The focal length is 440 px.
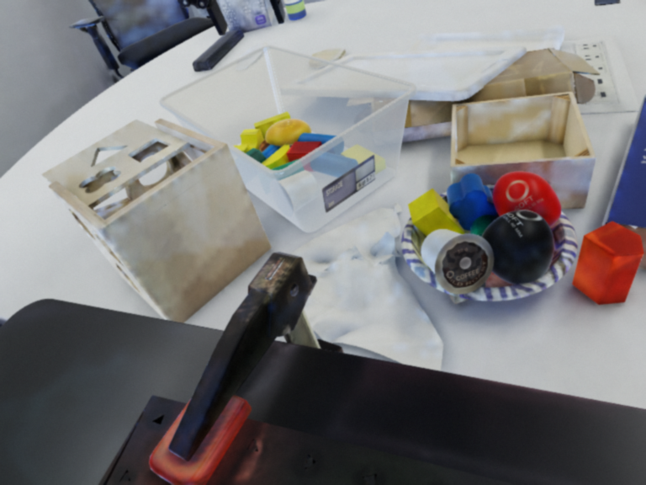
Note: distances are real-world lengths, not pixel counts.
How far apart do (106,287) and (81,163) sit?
0.151 metres

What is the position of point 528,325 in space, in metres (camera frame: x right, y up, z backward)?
(0.175, -0.070, -0.370)

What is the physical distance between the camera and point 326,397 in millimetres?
204

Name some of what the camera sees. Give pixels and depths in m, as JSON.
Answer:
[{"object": "black toy", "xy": [527, 246], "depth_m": 0.335}, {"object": "wooden shape sorter box", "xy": [152, 244], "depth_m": 0.403}, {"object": "red block", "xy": [602, 270], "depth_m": 0.345}, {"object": "yellow oval toy", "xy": [294, 126], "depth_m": 0.637}]

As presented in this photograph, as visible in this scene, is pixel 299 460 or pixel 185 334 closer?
pixel 299 460

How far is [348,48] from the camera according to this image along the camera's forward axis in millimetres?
917

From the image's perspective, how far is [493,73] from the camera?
562 millimetres

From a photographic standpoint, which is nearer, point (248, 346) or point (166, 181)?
point (248, 346)

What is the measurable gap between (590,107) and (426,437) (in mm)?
559

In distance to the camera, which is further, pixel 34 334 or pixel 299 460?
pixel 34 334

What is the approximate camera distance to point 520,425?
176mm

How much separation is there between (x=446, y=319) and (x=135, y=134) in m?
0.407

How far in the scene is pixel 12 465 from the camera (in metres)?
0.214

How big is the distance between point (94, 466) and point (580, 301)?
0.375 meters

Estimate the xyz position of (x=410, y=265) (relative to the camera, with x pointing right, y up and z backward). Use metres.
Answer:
(0.080, -0.021, -0.399)

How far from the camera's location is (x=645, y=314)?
0.353 metres

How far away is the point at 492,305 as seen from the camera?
0.392 meters

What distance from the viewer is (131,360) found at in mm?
245
